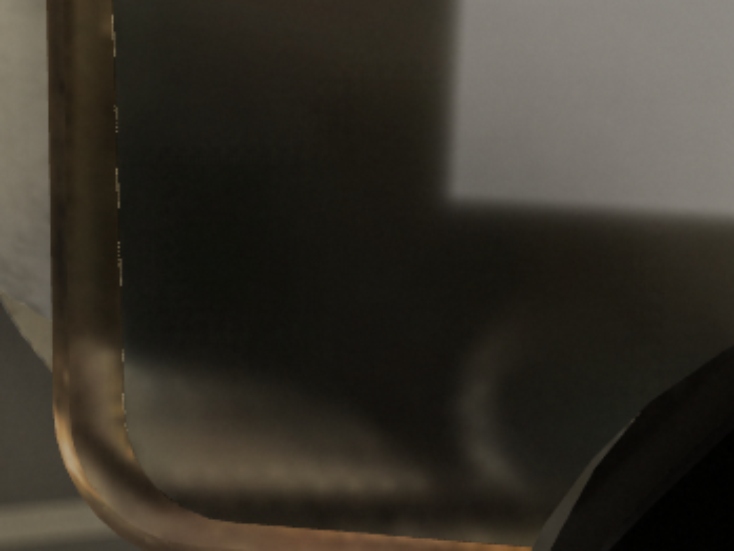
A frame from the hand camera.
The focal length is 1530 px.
The z-distance from the camera to the spot at pixel x=602, y=186 is 4.1 inches.
Going straight from the spot at pixel x=270, y=22 to the spot at pixel x=602, y=186 covers 1.0 inches.
The spot at pixel x=457, y=219 and the spot at pixel x=674, y=202 are 0.6 inches apart.
Relative to the camera, the spot at pixel x=213, y=459 sits at a depth of 4.1 inches.
